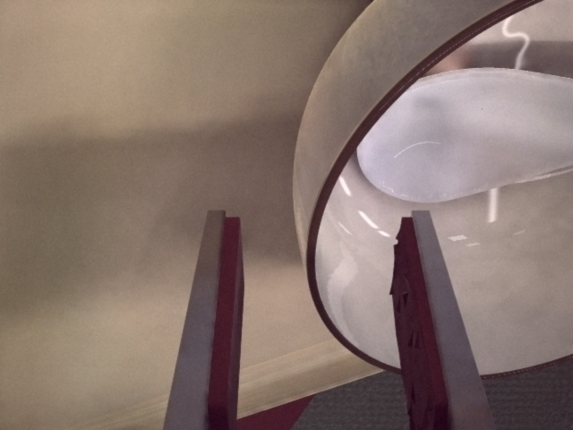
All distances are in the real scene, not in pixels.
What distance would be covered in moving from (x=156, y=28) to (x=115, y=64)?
0.048ft

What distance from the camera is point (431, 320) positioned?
117 mm

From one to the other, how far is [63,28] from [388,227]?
4.13 inches

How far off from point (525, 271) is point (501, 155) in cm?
3.9

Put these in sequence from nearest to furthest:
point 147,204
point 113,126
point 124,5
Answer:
point 124,5
point 113,126
point 147,204

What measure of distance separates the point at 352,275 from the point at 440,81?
5.5 cm

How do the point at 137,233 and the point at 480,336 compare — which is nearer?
the point at 480,336

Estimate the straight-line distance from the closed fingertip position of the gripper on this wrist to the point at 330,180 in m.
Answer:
0.02

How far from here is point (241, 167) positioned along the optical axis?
209mm

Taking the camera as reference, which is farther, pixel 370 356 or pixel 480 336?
pixel 480 336

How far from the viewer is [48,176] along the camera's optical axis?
197 mm

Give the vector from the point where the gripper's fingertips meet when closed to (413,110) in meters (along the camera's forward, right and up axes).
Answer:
(0.048, 0.029, 0.037)

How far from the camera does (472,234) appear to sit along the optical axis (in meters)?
0.21

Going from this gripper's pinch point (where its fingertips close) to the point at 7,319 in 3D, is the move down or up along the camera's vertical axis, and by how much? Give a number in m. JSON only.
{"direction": "down", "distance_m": 0.027}

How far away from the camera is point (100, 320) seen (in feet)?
0.79

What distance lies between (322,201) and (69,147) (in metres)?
0.09

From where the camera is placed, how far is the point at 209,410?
4.20 inches

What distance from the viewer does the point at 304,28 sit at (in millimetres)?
182

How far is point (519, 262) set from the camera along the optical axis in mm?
210

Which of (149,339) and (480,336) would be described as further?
(149,339)

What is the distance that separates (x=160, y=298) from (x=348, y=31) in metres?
0.13

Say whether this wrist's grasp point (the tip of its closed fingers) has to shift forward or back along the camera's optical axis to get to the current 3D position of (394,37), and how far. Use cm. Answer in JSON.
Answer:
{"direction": "back", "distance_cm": 1.8}

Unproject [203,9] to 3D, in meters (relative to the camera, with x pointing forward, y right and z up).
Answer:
(0.173, -0.021, 0.051)

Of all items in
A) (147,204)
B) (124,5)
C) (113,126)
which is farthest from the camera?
(147,204)

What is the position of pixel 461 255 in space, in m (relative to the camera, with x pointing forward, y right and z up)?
(0.213, 0.054, -0.013)

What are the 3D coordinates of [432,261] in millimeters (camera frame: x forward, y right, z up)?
(127, 27, -8)

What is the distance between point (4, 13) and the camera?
164 mm
